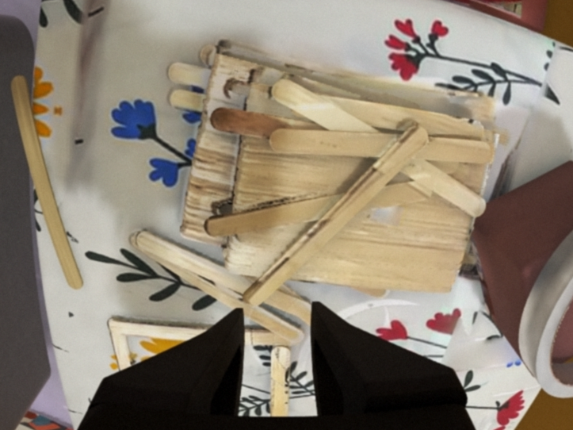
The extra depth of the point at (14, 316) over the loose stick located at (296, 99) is 0.20 meters.
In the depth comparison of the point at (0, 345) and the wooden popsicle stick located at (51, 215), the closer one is the wooden popsicle stick located at (51, 215).
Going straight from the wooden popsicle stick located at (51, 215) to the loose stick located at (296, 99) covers 0.16 meters.
